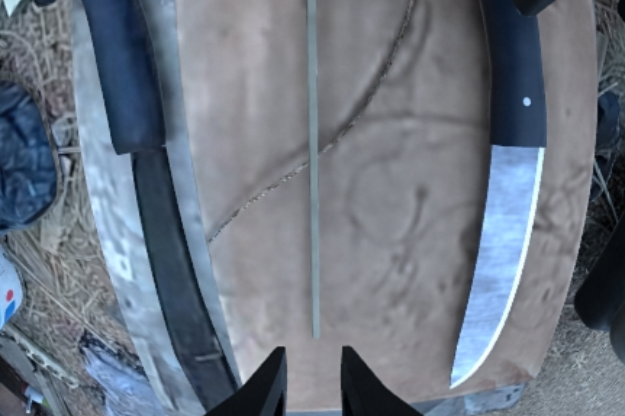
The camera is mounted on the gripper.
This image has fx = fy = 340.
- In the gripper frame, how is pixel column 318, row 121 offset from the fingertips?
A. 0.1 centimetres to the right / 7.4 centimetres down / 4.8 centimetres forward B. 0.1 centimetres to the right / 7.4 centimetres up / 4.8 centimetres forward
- B.
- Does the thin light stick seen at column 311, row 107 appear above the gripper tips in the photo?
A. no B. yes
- B.
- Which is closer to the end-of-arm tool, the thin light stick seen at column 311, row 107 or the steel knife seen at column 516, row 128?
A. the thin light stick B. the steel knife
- A.
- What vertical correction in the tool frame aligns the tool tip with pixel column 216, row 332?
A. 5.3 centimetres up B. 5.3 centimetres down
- B.
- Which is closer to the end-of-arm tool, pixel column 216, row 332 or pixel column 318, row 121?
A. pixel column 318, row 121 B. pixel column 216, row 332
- A.
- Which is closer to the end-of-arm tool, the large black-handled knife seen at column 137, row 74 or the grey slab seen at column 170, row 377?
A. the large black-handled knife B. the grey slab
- A.
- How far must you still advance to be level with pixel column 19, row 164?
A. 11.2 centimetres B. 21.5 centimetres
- B.
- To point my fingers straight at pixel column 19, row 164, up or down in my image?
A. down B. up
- B.
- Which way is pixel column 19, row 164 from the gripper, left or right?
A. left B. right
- A.
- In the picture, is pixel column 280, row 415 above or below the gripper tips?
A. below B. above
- A.
